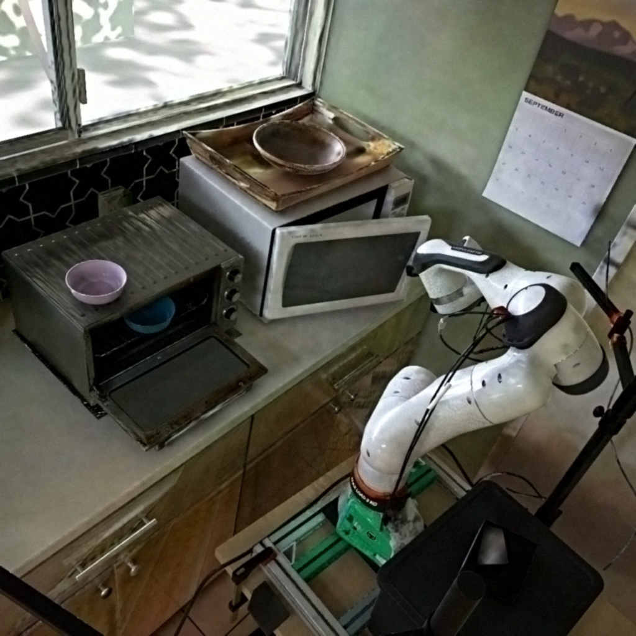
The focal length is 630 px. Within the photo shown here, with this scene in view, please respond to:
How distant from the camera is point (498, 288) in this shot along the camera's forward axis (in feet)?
4.014

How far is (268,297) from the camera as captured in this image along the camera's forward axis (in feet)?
5.293

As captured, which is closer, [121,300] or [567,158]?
[121,300]

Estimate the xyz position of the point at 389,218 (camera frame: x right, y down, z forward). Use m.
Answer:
(0.181, -0.253, 1.612)

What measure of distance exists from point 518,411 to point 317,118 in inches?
47.84

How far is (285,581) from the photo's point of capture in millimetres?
1297

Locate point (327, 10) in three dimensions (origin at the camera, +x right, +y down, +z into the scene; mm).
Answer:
(29, -920, 1890)

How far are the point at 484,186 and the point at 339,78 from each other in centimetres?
58.1

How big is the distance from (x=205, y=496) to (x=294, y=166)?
858 mm

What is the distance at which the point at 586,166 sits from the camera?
1.559m

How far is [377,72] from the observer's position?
1869 millimetres

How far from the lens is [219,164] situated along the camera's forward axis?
1.654 meters

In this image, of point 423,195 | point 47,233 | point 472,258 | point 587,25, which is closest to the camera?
point 472,258

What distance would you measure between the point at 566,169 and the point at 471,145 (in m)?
0.281

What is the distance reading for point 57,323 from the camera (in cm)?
129.6

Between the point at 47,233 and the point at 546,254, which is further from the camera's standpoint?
the point at 546,254

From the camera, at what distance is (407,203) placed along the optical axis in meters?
1.825
